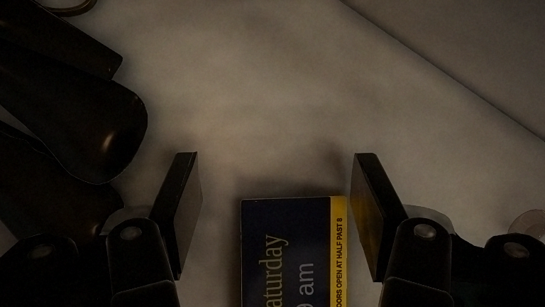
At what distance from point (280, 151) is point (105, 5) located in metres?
0.082

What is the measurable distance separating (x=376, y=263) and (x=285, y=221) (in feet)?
0.144

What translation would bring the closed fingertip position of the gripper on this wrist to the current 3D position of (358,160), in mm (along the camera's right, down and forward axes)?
(26, -4, -13)

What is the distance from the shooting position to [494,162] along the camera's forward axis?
0.497 feet

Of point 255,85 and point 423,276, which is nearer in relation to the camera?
point 423,276

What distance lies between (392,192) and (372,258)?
0.019m

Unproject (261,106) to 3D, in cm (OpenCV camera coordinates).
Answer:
(-0.4, -1.7, 15.0)

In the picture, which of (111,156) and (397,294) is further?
(111,156)

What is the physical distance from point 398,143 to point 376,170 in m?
0.032

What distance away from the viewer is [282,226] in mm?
145

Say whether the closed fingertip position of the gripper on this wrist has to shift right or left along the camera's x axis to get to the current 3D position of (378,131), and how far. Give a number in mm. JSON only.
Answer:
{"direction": "right", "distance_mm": 38}

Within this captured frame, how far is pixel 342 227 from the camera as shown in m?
0.149

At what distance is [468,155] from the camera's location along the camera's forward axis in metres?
0.151

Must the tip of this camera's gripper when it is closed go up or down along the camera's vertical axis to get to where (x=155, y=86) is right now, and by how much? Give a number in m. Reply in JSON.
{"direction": "up", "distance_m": 0.030}

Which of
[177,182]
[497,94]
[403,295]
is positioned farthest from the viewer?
[497,94]

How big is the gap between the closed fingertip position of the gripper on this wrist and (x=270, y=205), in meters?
0.013

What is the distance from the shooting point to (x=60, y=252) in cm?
8.9

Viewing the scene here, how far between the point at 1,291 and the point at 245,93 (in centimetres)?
9.5

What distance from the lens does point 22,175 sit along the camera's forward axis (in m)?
0.145

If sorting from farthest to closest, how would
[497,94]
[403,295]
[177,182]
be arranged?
1. [497,94]
2. [177,182]
3. [403,295]

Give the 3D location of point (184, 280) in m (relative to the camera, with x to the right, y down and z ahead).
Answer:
(-0.033, 0.047, 0.154)

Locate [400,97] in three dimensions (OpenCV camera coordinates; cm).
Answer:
(4.7, -2.0, 15.0)

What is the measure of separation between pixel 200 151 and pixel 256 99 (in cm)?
2.8

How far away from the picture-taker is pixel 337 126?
151mm

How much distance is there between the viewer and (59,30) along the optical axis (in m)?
0.140

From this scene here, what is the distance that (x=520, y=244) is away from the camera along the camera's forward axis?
0.090 m
